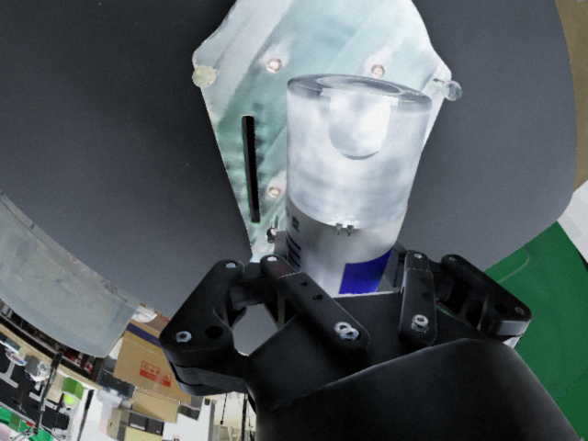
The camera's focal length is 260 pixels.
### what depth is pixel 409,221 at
around 27.0 centimetres

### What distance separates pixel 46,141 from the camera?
around 18.6 centimetres

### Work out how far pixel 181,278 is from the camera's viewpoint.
around 32.7 centimetres

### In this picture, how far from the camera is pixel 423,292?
around 8.6 centimetres

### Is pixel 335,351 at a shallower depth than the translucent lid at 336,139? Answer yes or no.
yes

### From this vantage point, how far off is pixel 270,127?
around 18.0 centimetres

